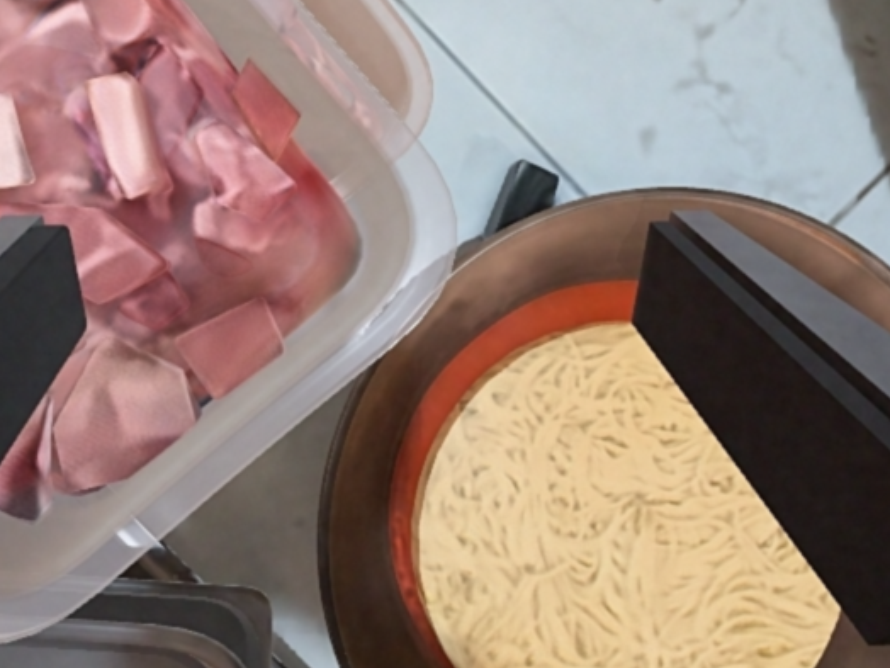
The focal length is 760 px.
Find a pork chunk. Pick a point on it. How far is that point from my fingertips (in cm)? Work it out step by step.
Where the fingertips would meet: pixel (360, 273), depth ≈ 8.3 cm
Pork chunk: pixel (238, 184), depth ≈ 34.1 cm
Forward = object depth − fingertip depth = 34.1 − 8.3 = 25.8 cm
Right of the fingertips ≈ -5.7 cm
Down from the fingertips ≈ -6.0 cm
Straight-line distance = √(forward² + right² + down²) = √(25.8² + (-5.7)² + (-6.0)²) = 27.1 cm
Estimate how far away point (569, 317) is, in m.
0.444
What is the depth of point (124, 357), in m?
0.336
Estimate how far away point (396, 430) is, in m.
0.430
